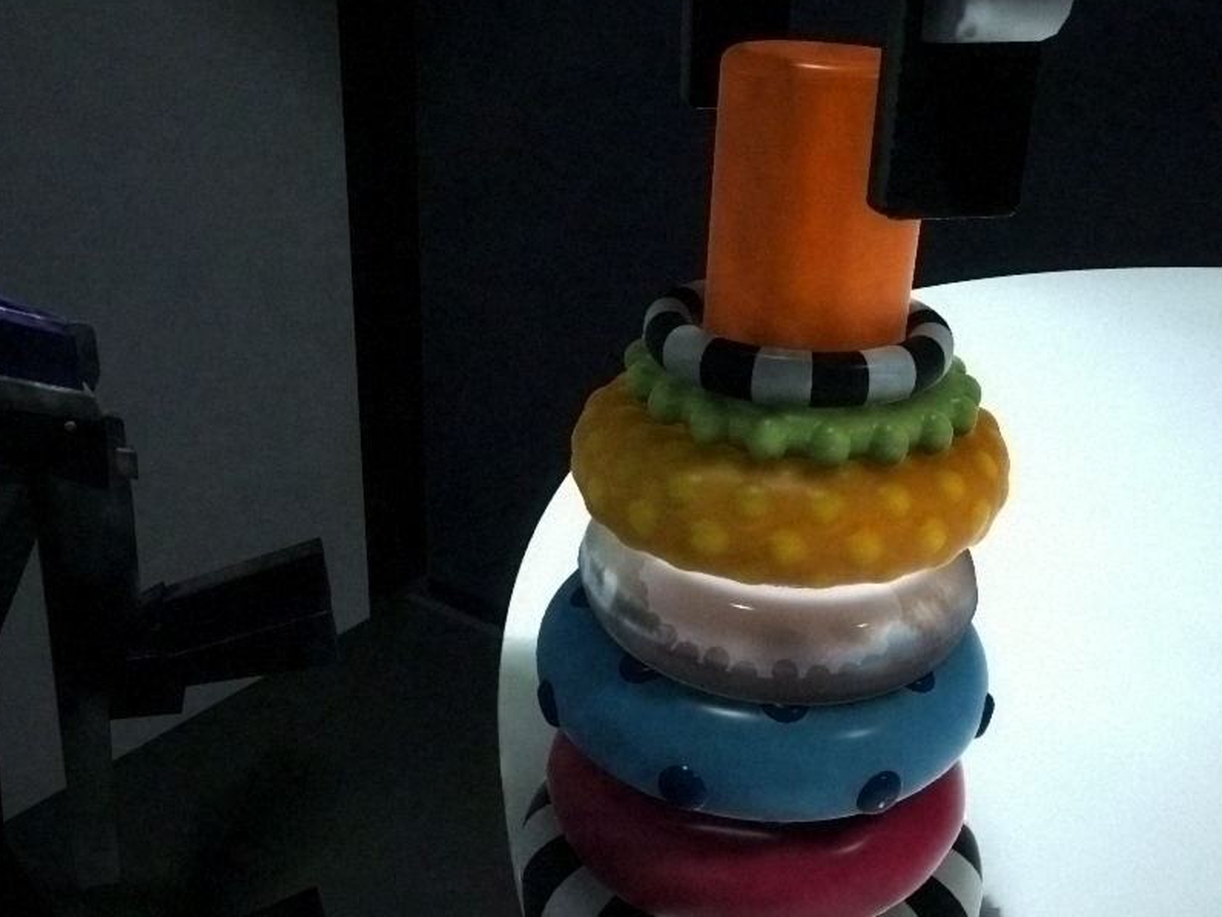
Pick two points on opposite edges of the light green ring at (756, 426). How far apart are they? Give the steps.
Actual size ≈ 6.4 cm
Edge pixels: (631, 395), (977, 417)
Size in pixels = √((977 - 631)² + (417 - 395)²) = 347 px
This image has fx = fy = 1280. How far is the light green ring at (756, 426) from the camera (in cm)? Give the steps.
Depth = focal length · actual size / size in pixels = 1280 · 6.4 / 347 = 23.6 cm
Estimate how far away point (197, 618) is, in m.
0.541
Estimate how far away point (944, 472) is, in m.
0.229
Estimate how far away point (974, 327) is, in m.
0.704
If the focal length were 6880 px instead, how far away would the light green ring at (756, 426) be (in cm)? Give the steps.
Depth = focal length · actual size / size in pixels = 6880 · 6.4 / 347 = 126.9 cm
